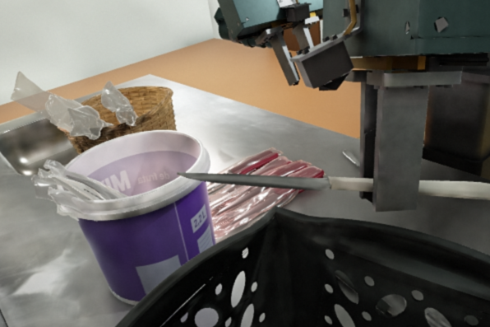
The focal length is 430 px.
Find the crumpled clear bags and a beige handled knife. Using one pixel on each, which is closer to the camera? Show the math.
Crumpled clear bags: pixel (76, 123), depth ≈ 72.9 cm
Beige handled knife: pixel (294, 184), depth ≈ 24.4 cm
Depths: 24.4 < 72.9
Closer to the camera: beige handled knife
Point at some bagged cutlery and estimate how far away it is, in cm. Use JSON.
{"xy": [65, 199], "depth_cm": 46.7}
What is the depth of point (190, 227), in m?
0.52
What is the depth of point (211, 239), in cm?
57.6
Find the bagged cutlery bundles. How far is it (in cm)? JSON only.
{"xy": [77, 189], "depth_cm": 45.3}
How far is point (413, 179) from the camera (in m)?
0.24
